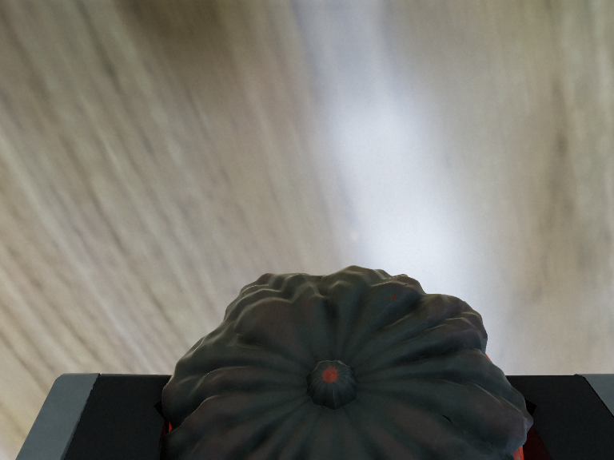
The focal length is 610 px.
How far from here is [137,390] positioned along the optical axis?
72mm

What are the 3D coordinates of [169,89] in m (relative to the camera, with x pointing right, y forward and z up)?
(-0.032, 0.144, 0.033)

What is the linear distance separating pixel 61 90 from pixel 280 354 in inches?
4.14

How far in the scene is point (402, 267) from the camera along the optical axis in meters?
0.171

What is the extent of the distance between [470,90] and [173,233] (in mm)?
83

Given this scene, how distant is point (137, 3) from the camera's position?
0.134 m

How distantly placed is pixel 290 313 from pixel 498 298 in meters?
0.124

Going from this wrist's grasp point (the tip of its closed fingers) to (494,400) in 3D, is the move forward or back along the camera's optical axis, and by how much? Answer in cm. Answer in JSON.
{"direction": "back", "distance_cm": 2.1}

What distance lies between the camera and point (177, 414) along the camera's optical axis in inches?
2.67

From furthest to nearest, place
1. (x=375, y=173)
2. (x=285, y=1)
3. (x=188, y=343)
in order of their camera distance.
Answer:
(x=188, y=343) > (x=375, y=173) > (x=285, y=1)

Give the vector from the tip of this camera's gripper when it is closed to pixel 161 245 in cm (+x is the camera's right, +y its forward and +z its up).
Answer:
(-4.3, 7.9, 2.0)

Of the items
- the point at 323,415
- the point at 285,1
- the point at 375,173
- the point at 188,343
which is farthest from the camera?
the point at 188,343

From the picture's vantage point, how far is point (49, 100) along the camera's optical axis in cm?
14.2

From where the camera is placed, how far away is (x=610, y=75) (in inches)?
5.93

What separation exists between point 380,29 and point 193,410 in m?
0.104

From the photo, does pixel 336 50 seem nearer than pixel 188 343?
Yes

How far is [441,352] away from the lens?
0.066m

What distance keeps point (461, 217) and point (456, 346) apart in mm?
102

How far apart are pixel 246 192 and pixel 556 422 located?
0.335 ft

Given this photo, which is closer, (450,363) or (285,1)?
(450,363)

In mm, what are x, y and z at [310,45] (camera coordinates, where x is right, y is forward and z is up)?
(1, 142, 42)

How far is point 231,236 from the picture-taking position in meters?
0.163

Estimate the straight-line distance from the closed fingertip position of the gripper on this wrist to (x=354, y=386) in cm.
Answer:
2.4

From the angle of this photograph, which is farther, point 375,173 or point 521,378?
point 375,173

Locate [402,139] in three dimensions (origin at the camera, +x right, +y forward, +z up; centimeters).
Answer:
(2.4, 15.4, 2.2)

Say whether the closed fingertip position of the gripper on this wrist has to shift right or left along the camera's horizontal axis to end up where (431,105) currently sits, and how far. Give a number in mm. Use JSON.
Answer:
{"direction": "right", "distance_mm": 26}

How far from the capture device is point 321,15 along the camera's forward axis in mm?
139
